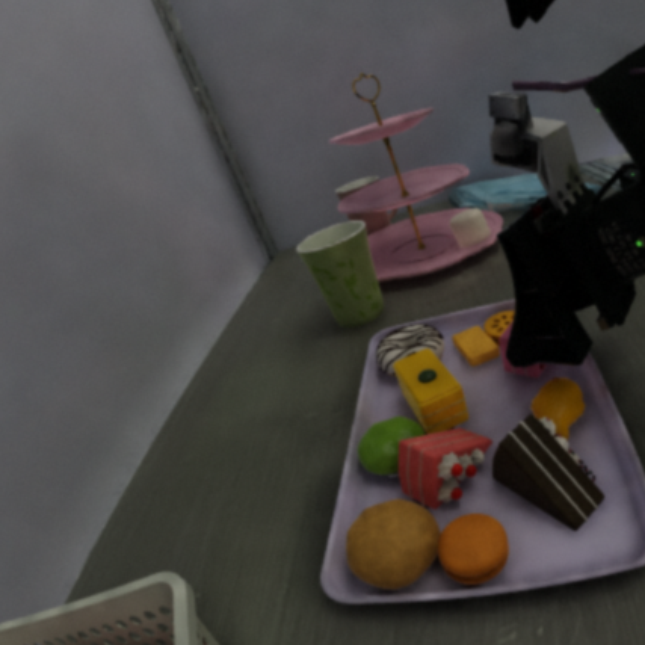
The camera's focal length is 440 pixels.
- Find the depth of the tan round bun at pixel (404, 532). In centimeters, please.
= 22.4
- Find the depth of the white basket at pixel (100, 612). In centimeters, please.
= 19.8
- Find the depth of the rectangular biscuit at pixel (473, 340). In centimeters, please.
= 39.5
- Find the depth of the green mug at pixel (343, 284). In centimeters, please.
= 50.5
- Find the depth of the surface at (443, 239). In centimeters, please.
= 68.5
